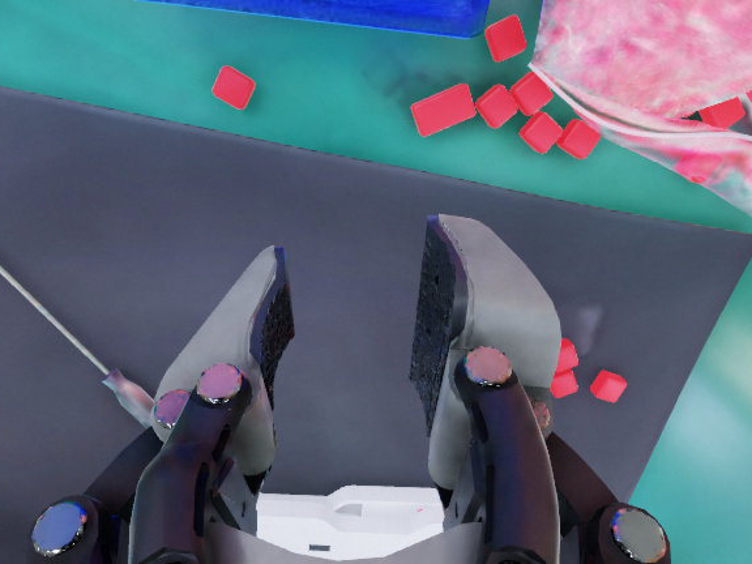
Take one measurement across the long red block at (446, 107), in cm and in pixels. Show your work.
True size ≈ 2.1 cm
Edges: (415, 121), (471, 98)
Size in pixels = sqrt((471 - 415)^2 + (121 - 98)^2) = 61 px
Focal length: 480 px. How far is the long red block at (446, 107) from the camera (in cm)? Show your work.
Distance = focal length * true size / size in pixels = 480 * 2.1 / 61 = 16.5 cm
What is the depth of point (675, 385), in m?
0.227
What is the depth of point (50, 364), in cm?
21.4
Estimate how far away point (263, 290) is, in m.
0.110
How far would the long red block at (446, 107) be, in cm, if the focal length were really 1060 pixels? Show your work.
Distance = focal length * true size / size in pixels = 1060 * 2.1 / 61 = 36.5 cm
